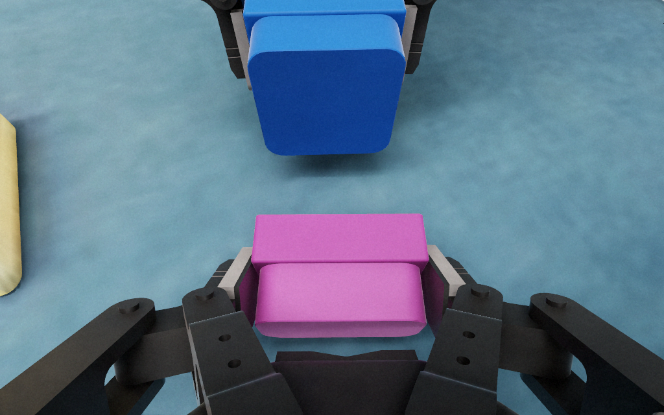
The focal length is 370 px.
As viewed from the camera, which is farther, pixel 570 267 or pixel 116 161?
pixel 116 161

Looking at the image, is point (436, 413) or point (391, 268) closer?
point (436, 413)

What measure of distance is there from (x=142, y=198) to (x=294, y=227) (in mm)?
105

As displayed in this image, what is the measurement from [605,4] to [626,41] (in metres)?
0.04

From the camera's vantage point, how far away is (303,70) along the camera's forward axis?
0.450 feet

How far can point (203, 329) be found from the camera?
0.08 metres

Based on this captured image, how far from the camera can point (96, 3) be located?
28.3cm

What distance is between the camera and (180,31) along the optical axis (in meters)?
0.27

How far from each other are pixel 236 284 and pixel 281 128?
0.256 feet

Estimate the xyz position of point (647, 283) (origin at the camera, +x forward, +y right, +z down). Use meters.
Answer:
(0.171, 0.147, 0.036)

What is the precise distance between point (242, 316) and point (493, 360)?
53 mm

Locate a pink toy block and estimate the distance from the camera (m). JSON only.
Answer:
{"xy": [370, 251], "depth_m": 0.129}

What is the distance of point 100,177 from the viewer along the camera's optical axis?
0.20 meters

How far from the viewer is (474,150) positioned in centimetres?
21.1

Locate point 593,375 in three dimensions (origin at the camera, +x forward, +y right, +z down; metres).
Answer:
(0.079, 0.056, 0.036)

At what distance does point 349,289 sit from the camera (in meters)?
0.12

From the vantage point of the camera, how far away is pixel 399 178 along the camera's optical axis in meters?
0.20

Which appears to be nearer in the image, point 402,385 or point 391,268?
point 402,385
